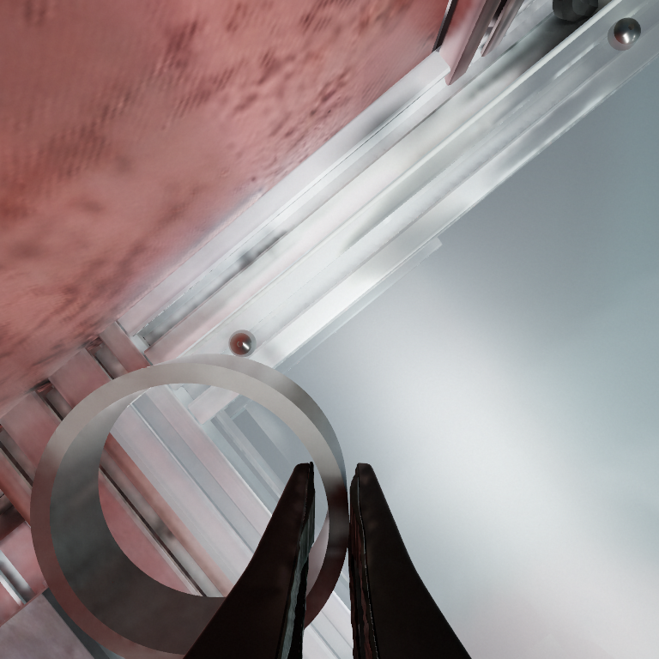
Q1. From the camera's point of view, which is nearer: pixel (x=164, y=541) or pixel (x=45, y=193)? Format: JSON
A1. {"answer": "pixel (x=45, y=193)"}

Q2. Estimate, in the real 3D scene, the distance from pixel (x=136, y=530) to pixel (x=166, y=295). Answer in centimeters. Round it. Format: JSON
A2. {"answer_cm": 10}

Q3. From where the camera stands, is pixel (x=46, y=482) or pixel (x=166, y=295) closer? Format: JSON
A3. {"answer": "pixel (x=46, y=482)"}

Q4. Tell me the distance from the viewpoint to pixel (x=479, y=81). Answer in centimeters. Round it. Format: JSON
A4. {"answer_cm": 14}

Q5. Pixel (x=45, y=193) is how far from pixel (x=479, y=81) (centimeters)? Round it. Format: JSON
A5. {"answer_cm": 16}

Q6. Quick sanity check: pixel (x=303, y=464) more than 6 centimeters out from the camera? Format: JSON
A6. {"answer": true}

